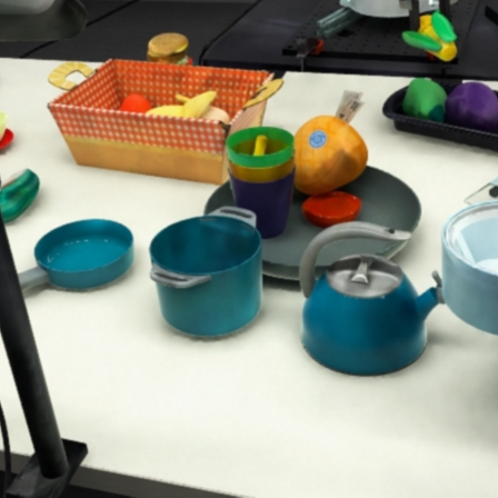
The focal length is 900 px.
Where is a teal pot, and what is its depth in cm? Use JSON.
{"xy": [211, 255], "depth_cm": 97.5}
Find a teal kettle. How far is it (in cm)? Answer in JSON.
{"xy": [365, 339], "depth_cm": 82.2}
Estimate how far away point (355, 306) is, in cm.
82.4
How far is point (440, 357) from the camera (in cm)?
85.6
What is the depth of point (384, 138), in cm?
127.2
